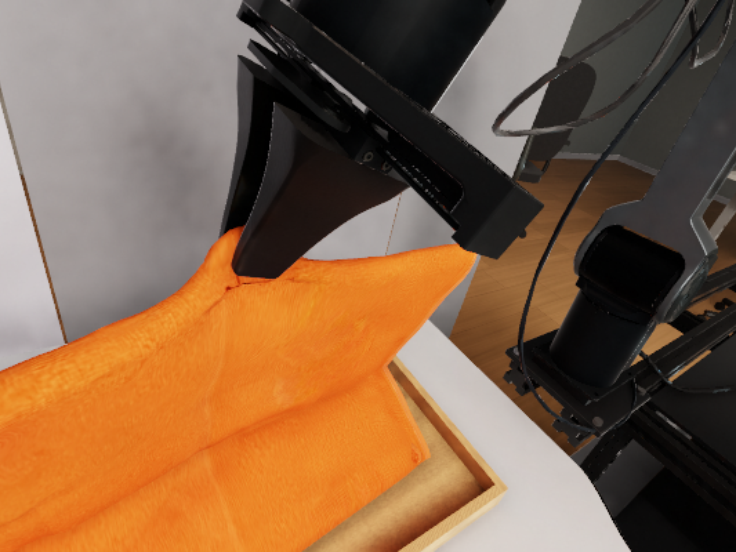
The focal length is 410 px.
**Depth to point (x=499, y=409), please.
A: 16.1 cm
B: 44.3 cm
C: 26.8 cm**
B

**how far is it point (x=225, y=18) to the wooden tray wall @ (x=493, y=496)
A: 66.7 cm
B: 45.3 cm**
B

**how far between point (x=475, y=224) and point (x=370, y=416)
A: 11.4 cm
B: 46.3 cm
C: 18.1 cm
D: 29.0 cm**
D

**Tell which is farther away: point (x=507, y=362) or point (x=453, y=456).
A: point (x=453, y=456)
B: point (x=507, y=362)**
B

**How far away from the viewer does the wooden tray wall @ (x=493, y=496) sit?
A: 33.0 cm
B: 22.9 cm**
A

